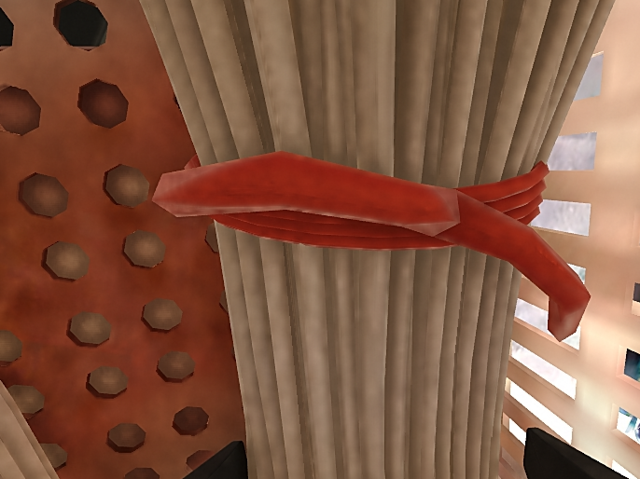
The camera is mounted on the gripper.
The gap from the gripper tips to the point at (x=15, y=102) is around 0.144 m.
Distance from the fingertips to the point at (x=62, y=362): 0.102 m.
